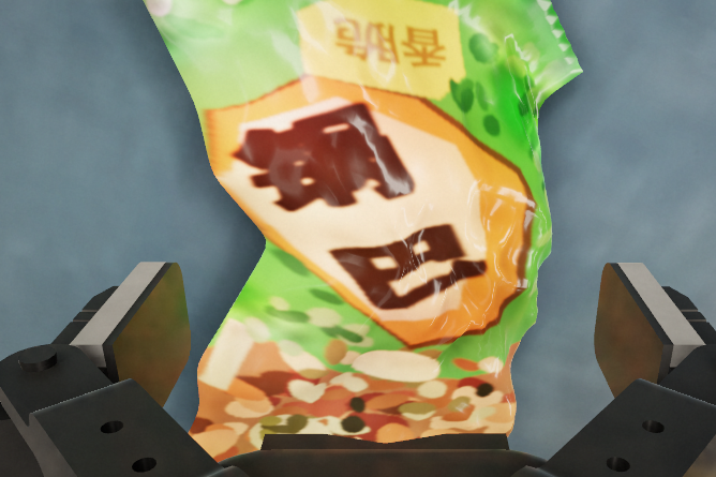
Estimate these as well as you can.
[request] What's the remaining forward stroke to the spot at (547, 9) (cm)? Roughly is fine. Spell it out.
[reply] Four centimetres.
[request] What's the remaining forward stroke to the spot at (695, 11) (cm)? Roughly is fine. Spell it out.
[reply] Five centimetres.
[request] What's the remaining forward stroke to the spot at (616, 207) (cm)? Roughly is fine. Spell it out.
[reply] Five centimetres.
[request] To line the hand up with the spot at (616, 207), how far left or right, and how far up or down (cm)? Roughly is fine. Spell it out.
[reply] Six centimetres right, zero centimetres up.
